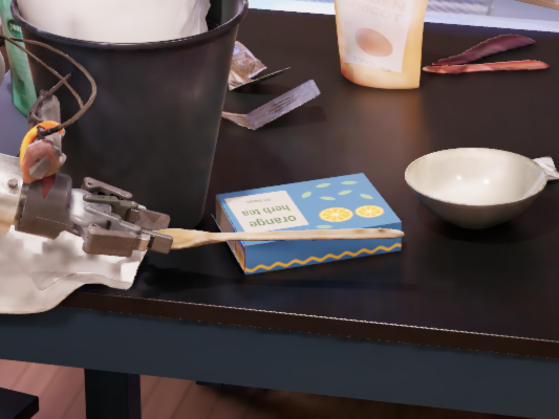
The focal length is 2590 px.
Query: Compare the depth of the wooden spoon at pixel column 192, row 240 and the dark red utensil handle at pixel column 484, row 48; which is closer to the camera? Tell me briefly.
Result: the wooden spoon
Query: Compare the depth of the surface at column 153, row 130 and the metal spatula at pixel column 237, row 83; which is closer to the camera? Tell me briefly.
Result: the surface at column 153, row 130
Query: Compare the depth of the surface at column 337, row 301 and the surface at column 437, row 71; which is closer to the camera? Tell me briefly.
Result: the surface at column 337, row 301
Query: Q: distance between the dark red utensil handle at pixel column 484, row 48 and the bowl at pixel column 452, row 190 in metres? Tell me briefly.
Result: Estimated: 0.51 meters.
Query: Checking: how far is the surface at column 256, row 160 from my camera right now in metres? Tell me briefly.
Result: Maybe 3.28 meters.
